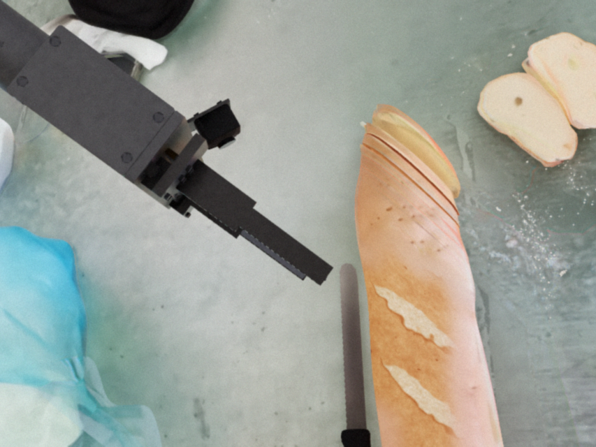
1. If you stretched a string from the long bread loaf at (422, 409) straight to point (473, 413), how long would it be in centimeters? Round it. Tell me briefly.
About 4cm apart.
2. Tell me the distance between the camera and the long bread loaf at (422, 409). Report lengths in centimeters. Round it. Tell me briefly.
Maybe 54cm.
3. I want to know how far the black handled bread knife at (352, 343) is from the camera. Report lengths in centimeters. Round it. Tell me briefly.
It's about 66cm away.
4. In this photo, does point (123, 68) lie less than 190cm from the point the shot was taken from? (Y/N)
Y
